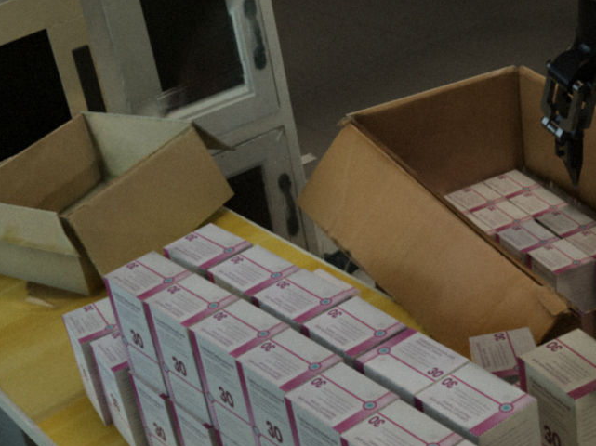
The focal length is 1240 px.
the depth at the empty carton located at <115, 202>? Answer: 137.5 centimetres
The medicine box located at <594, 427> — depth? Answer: 78.9 centimetres
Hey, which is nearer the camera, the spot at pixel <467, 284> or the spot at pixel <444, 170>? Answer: The spot at pixel <467, 284>
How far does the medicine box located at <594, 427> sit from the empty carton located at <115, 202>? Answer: 72.0 centimetres
